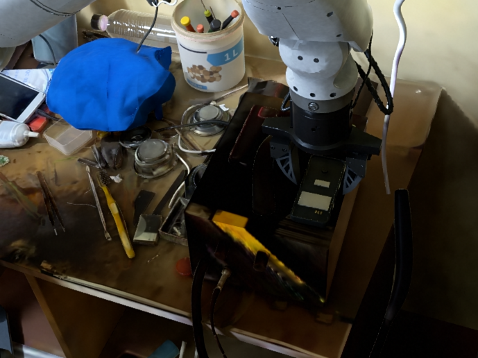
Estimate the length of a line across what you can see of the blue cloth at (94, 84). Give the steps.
True span ≈ 21.2 cm
Edges: (48, 84), (176, 84)
Span in the image = 176 - 48 = 128 px
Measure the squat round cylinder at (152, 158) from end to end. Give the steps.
True span ≈ 7.1 cm
Edges: (134, 169), (171, 147)
Span in the image = √((171 - 134)² + (169 - 147)²) = 43 px
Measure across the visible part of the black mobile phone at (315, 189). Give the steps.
True span ≈ 5.2 cm
Edges: (300, 185), (337, 196)
Span in the image = √((337 - 300)² + (196 - 185)²) = 39 px
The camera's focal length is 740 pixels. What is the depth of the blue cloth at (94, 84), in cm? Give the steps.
Depth = focal length · true span / span in the image = 740 · 21.2 / 128 = 122.6 cm
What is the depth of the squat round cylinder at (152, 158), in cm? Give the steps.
Depth = focal length · true span / span in the image = 740 · 7.1 / 43 = 122.2 cm
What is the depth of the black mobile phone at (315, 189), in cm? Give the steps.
Depth = focal length · true span / span in the image = 740 · 5.2 / 39 = 98.7 cm
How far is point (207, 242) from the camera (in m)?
0.999
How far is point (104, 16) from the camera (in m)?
1.449
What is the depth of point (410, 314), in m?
1.856
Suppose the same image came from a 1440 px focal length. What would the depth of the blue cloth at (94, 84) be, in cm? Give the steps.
Depth = focal length · true span / span in the image = 1440 · 21.2 / 128 = 238.5 cm
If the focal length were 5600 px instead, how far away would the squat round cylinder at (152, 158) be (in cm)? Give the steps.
Depth = focal length · true span / span in the image = 5600 · 7.1 / 43 = 924.7 cm
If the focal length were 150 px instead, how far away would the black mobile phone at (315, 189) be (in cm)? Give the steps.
Depth = focal length · true span / span in the image = 150 · 5.2 / 39 = 20.0 cm
